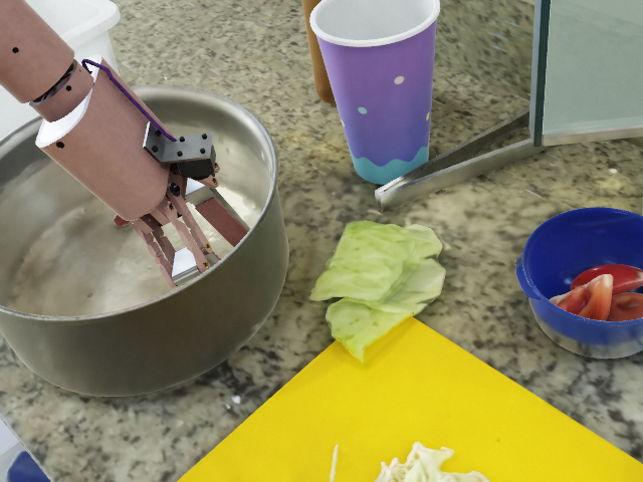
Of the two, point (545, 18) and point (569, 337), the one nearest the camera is point (545, 18).
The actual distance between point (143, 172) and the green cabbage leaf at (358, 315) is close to 19.7 cm.
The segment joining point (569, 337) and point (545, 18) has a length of 27.8 cm.
